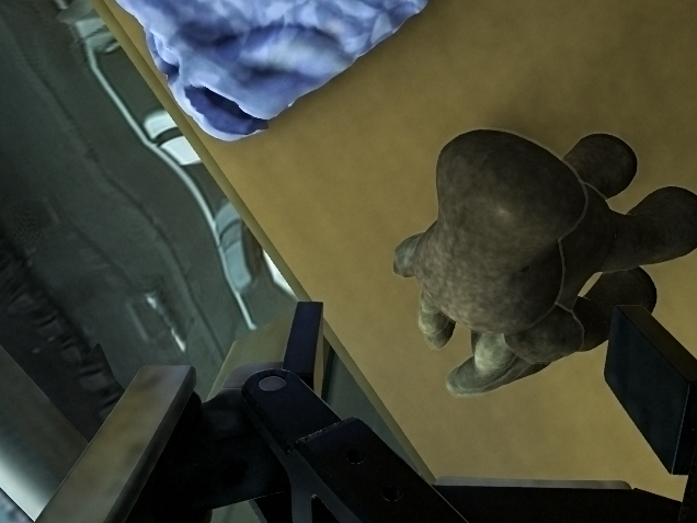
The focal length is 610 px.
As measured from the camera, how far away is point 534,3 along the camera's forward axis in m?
0.34

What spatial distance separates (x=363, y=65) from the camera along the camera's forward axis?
363mm

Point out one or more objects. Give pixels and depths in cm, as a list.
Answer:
- brown plush animal [520,272]: 20.8 cm

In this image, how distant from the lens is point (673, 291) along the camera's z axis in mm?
407

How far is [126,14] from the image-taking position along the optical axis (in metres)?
0.36

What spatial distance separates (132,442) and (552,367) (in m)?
0.39

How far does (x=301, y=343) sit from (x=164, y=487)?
40mm

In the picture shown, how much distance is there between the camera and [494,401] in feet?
1.48

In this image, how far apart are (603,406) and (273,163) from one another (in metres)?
0.29

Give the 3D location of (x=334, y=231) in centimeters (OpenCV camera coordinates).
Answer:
(-0.9, -2.0, 40.7)

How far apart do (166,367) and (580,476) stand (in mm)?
443

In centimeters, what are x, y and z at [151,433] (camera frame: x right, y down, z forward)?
(-3.0, 2.7, 9.4)

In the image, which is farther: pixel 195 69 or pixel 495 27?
pixel 495 27

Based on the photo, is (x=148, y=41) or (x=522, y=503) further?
(x=148, y=41)

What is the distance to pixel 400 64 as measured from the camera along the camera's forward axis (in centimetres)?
36.1

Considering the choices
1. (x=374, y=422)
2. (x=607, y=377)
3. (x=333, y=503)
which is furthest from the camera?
(x=374, y=422)

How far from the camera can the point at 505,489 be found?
92 millimetres

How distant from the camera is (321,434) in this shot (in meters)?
0.09
